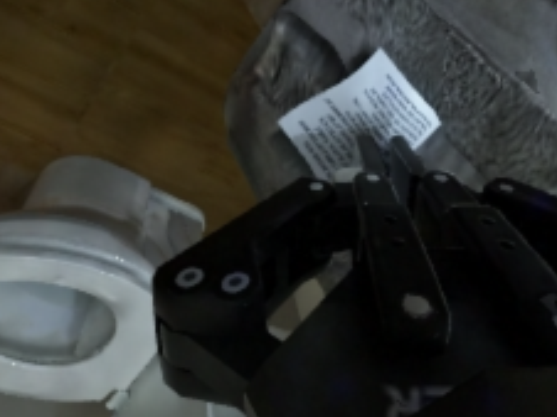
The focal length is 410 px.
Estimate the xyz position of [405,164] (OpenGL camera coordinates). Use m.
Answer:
(0.046, 0.018, -0.139)

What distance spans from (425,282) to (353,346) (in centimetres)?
1.8

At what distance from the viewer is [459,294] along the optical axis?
88 mm

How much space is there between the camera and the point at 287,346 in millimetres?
80

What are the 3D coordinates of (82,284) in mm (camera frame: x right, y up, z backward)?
(-344, -112, -829)

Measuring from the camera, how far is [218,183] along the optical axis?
4.069ft

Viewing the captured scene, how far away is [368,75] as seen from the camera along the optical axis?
6.28 inches

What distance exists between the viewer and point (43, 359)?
100.9cm

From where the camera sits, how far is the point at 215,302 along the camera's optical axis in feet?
0.283

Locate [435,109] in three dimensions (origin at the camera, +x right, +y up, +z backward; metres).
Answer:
(0.076, 0.049, -0.180)

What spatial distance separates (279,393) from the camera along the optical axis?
0.240ft

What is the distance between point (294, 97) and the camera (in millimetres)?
181

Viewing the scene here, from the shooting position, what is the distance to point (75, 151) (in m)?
1.106
